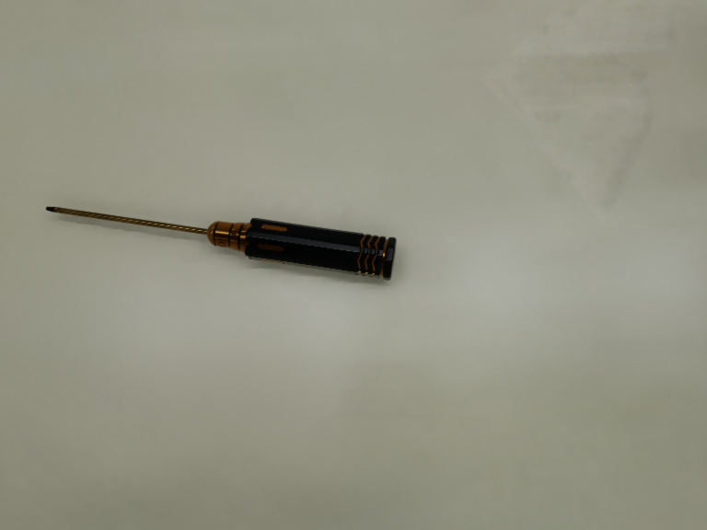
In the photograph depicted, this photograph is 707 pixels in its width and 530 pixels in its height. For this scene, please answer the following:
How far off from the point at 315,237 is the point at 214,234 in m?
0.05

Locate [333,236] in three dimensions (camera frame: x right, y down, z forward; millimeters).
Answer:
(-9, -13, 276)

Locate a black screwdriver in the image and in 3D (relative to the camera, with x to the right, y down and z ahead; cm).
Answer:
(329,245), at (-1.1, -0.9, 27.4)

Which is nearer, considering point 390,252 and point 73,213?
point 390,252

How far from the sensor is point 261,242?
10.88 inches

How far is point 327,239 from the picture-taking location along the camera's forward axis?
0.901 feet

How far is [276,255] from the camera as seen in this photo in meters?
0.28

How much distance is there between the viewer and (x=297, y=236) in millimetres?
275

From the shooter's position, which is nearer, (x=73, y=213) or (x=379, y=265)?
(x=379, y=265)

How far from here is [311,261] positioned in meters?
0.28

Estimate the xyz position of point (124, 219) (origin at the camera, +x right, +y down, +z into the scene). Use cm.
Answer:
(-10.6, -2.1, 29.0)

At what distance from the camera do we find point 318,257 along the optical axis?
0.28 meters

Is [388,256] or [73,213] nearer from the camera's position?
[388,256]

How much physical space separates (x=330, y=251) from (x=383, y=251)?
0.076 ft

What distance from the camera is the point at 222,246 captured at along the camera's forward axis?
285 mm

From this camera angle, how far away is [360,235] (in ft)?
0.91
